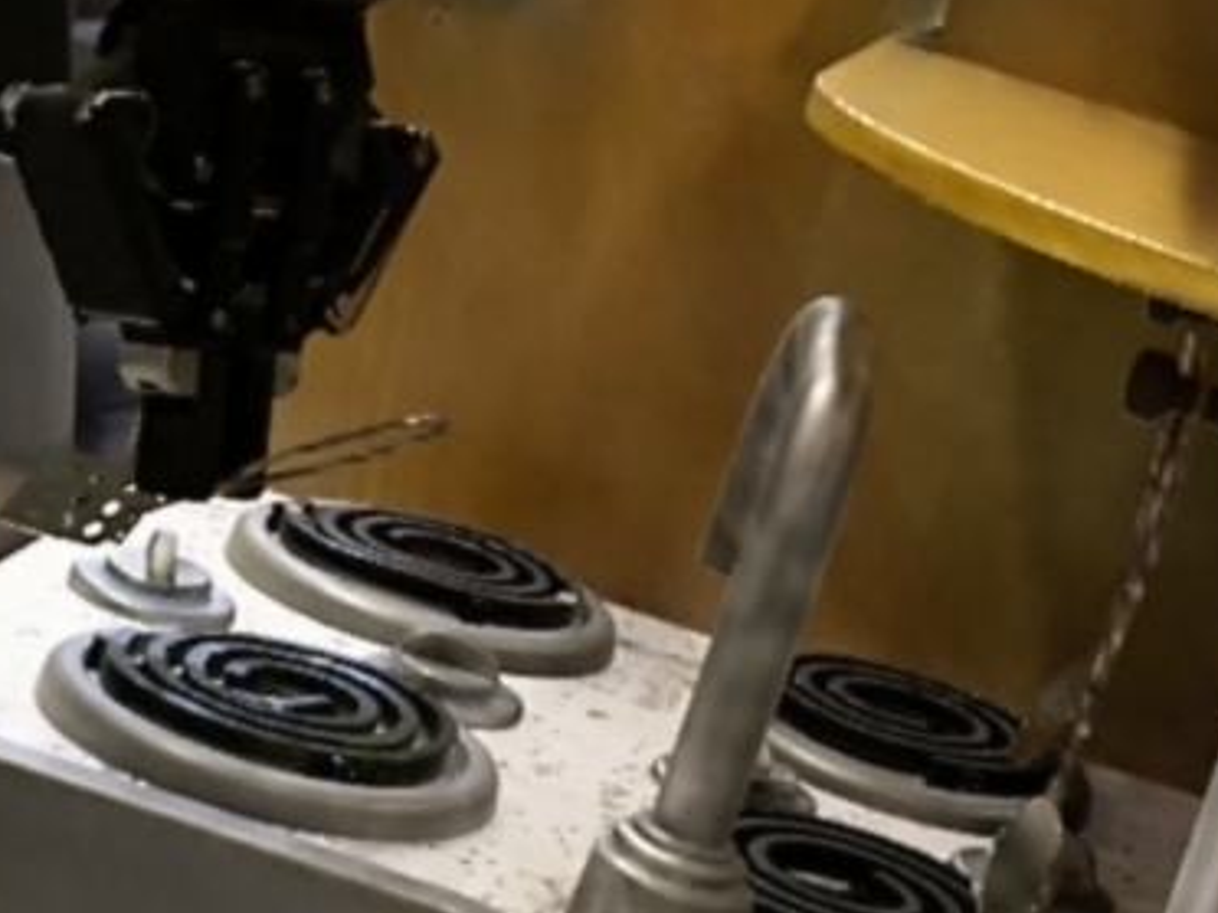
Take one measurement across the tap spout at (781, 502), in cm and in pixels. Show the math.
True size ~ 12.6 cm
Edges: (671, 834), (848, 301)
Apparent size = sqrt((848 - 671)**2 + (834 - 301)**2) = 562 px
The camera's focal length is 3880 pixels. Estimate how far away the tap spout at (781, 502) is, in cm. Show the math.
Depth = focal length * true size / apparent size = 3880 * 12.6 / 562 = 87.0 cm
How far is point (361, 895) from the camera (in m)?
1.013
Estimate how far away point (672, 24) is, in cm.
131.6
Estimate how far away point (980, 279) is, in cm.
131.7
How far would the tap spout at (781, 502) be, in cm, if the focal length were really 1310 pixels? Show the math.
Depth = focal length * true size / apparent size = 1310 * 12.6 / 562 = 29.4 cm
